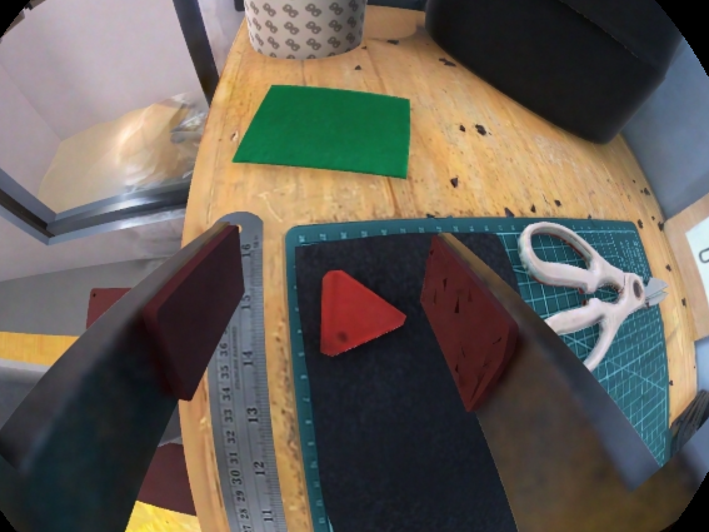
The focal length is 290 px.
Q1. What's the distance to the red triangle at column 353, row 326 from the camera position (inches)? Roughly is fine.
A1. About 5 in.

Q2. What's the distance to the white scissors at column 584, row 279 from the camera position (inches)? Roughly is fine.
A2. About 5 in.

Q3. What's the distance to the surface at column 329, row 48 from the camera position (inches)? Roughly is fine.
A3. About 7 in.

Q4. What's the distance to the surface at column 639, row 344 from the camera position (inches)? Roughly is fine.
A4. About 5 in.

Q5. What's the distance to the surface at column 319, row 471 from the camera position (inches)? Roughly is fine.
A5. About 4 in.

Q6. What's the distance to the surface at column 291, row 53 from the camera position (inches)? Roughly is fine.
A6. About 7 in.

